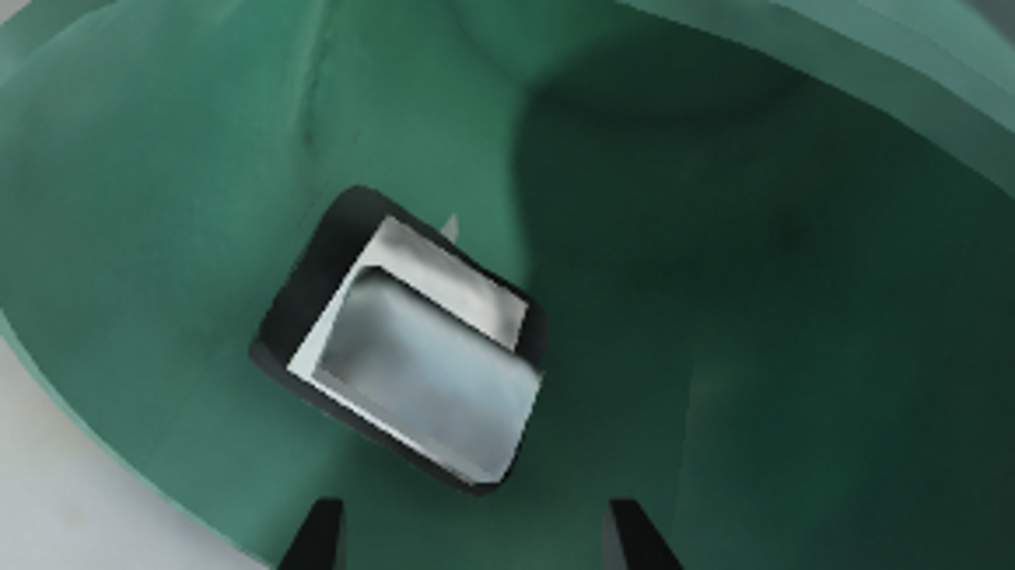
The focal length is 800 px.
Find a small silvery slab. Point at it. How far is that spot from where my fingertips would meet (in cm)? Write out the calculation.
Where the fingertips would meet: at (474, 517), depth ~ 12.3 cm
Small silvery slab: at (474, 396), depth ~ 17.9 cm
Ahead = object depth - fingertip depth = 17.9 - 12.3 = 5.6 cm
Right of the fingertips ~ 0.3 cm
Down from the fingertips ~ -0.6 cm
Distance = sqrt(ahead**2 + right**2 + down**2) = sqrt(5.6**2 + 0.3**2 + (-0.6)**2) = 5.6 cm
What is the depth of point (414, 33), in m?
0.28
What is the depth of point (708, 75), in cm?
28.7
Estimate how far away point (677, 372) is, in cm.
22.4
